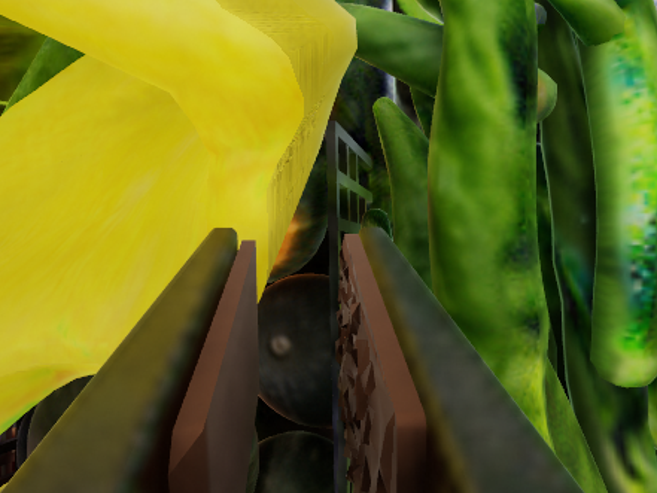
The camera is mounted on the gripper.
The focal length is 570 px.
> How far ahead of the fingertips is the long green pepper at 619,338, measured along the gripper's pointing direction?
87 millimeters.
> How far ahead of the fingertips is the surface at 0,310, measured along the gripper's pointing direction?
36 millimeters.
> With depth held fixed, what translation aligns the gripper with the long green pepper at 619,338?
Right: 103 millimeters, then down: 47 millimeters.
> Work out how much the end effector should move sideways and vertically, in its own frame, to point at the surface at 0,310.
Left: 66 millimeters, then down: 15 millimeters.
